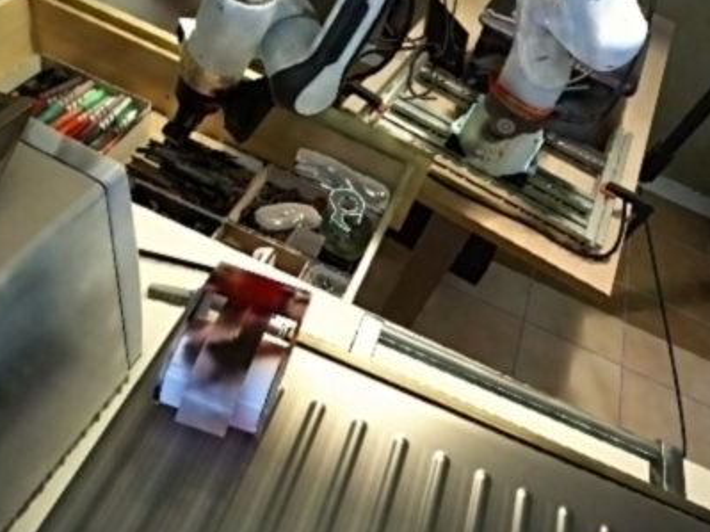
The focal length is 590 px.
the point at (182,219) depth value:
0.960 meters
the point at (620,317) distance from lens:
2.076 meters
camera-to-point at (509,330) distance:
1.932 meters
